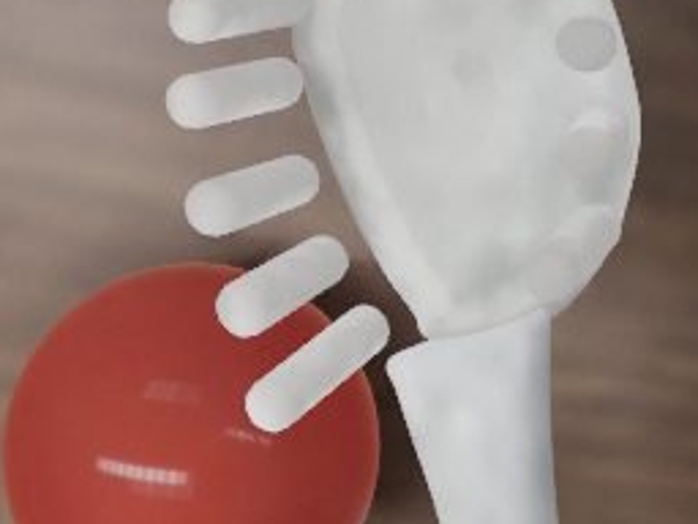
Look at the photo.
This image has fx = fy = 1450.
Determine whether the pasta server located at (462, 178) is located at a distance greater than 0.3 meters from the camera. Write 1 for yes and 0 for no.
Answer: 0
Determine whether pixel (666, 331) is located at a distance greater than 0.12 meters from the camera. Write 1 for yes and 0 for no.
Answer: 1
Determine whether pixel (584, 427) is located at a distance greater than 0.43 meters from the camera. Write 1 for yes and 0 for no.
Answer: 0
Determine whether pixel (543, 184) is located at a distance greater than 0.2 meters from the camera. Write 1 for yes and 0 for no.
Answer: 0
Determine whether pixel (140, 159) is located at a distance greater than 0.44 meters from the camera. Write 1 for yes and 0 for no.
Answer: 0
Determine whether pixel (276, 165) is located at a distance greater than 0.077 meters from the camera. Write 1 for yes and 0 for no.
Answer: 1
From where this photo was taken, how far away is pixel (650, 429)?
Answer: 0.196 meters.
